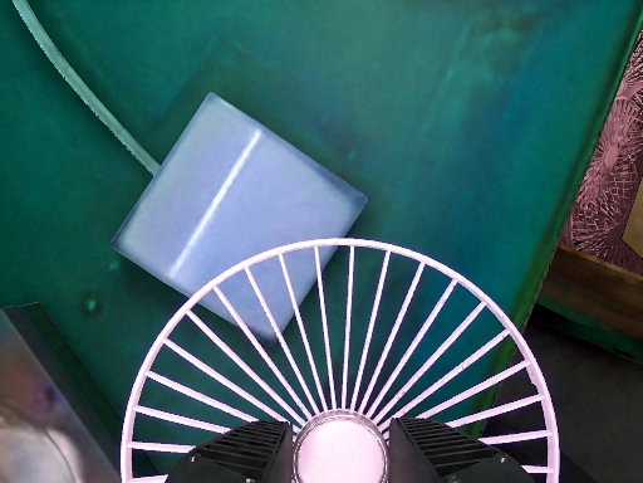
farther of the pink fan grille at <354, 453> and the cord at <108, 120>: The cord.
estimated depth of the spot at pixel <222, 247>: 23.2 cm.
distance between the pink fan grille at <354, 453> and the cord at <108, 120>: 18.2 cm.
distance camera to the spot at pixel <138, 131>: 26.0 cm.
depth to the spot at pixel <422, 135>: 26.0 cm.
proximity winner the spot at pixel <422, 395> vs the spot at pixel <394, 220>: The spot at pixel <422, 395>.
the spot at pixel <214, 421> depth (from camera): 25.9 cm.
